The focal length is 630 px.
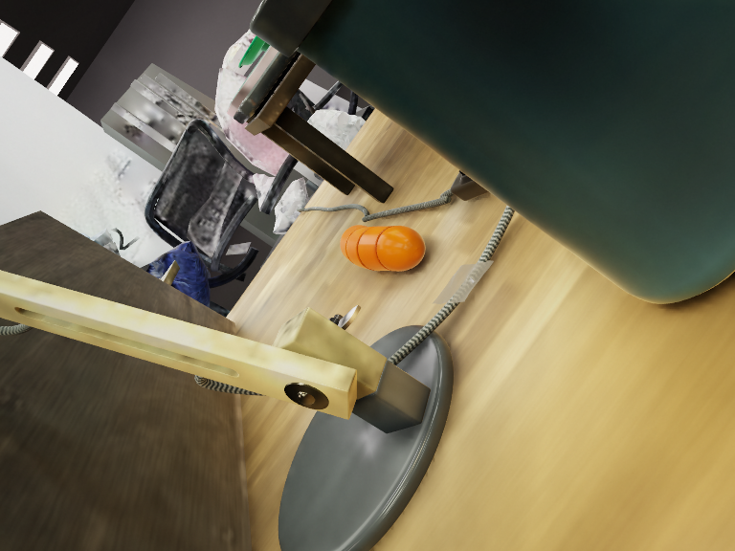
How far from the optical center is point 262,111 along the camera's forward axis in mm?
554

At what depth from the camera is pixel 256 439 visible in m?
0.517

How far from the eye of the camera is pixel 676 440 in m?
0.190

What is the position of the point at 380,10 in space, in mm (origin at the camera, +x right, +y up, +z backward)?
(3, 67, -159)

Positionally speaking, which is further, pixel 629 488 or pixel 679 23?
pixel 629 488

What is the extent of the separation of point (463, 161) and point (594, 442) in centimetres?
10.7

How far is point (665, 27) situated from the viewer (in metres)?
0.168

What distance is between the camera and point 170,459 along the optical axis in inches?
17.18

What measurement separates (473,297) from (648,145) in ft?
0.582

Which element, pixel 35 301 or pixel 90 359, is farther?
pixel 90 359

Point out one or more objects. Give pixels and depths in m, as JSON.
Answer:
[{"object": "orange toy carrot", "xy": [355, 258], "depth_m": 0.491}, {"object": "dark brown small stool", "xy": [350, 172], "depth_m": 0.595}, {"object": "desk lamp", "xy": [404, 423], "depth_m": 0.305}]

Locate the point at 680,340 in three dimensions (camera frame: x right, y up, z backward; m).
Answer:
(0.105, -0.022, -0.211)

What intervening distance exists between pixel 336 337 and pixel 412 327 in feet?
0.301

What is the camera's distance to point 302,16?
0.160 metres

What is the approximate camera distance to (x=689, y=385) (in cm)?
19.7

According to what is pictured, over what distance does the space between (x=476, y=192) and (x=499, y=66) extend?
0.254 meters

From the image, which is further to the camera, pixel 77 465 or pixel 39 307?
pixel 77 465

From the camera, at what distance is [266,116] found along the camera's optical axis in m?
0.555
